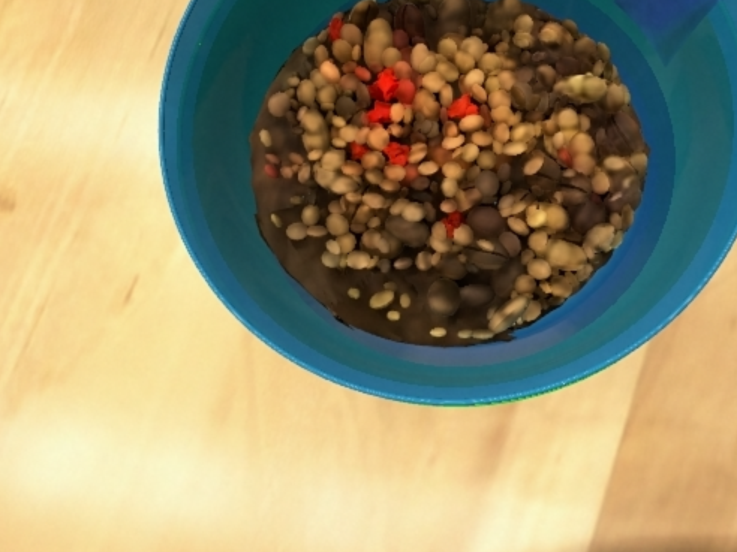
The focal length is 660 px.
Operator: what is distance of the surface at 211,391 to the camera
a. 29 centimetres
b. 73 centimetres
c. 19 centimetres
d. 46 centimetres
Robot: c.
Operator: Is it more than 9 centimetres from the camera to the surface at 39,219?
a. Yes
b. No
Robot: a.
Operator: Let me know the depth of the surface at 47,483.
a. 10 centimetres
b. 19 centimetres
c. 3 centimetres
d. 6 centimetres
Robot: b.
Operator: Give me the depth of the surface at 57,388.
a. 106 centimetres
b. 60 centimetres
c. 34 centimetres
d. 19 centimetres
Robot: d.
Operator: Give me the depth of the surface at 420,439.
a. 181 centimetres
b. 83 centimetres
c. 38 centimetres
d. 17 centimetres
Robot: d.
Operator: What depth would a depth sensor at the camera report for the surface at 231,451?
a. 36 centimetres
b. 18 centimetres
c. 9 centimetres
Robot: b.
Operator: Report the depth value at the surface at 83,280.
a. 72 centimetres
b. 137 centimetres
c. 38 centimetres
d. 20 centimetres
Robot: d.
